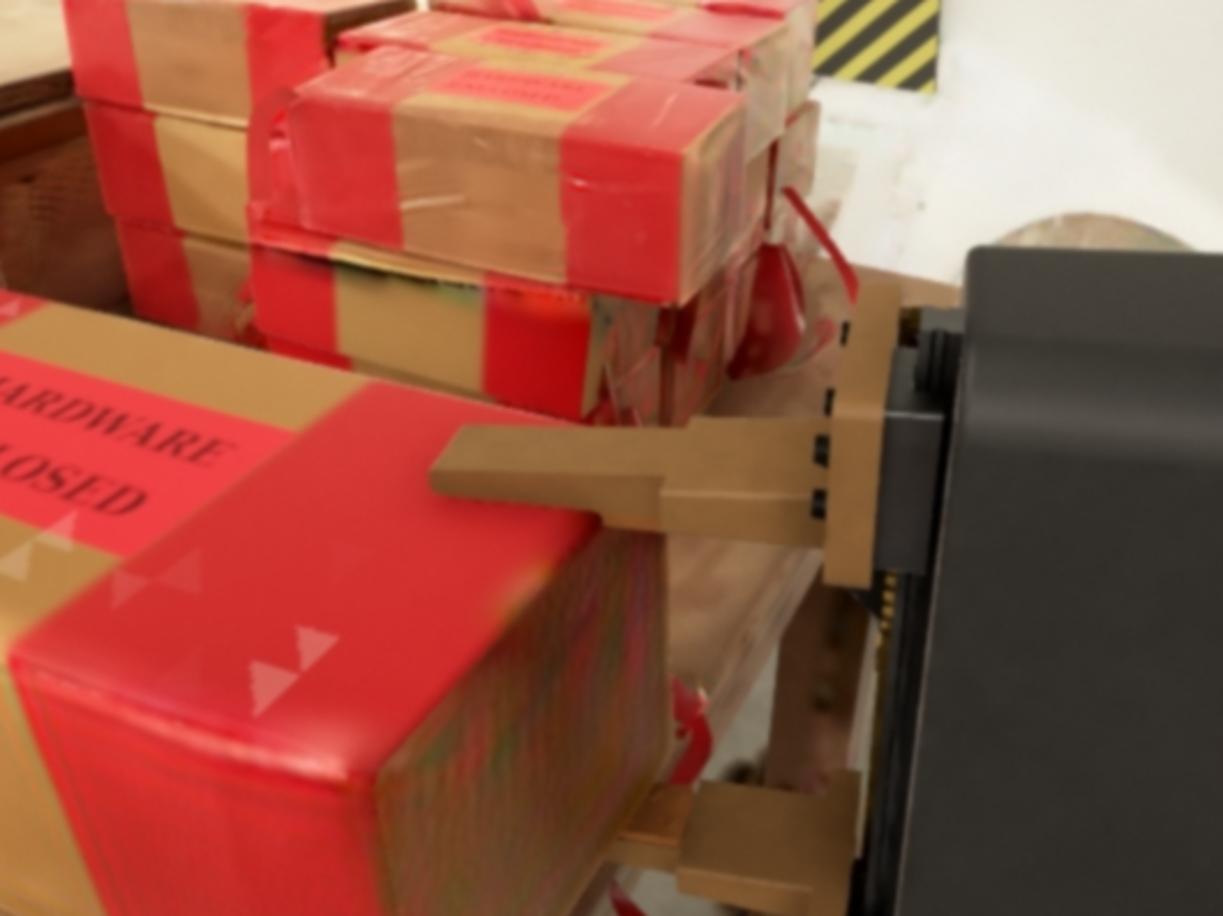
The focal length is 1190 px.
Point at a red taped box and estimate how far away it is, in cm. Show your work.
Pixel: (471, 141)
Edge pixels: (247, 129), (742, 205)
Apparent size = √((742 - 247)² + (205 - 129)²) = 501 px
Actual size ≈ 20.8 cm
Depth = focal length · actual size / apparent size = 1190 · 20.8 / 501 = 49.4 cm
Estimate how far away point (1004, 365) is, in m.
0.13
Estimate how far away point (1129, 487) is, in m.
0.13
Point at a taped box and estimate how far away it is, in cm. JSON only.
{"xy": [93, 582], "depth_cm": 16.1}
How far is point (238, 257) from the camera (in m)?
0.71
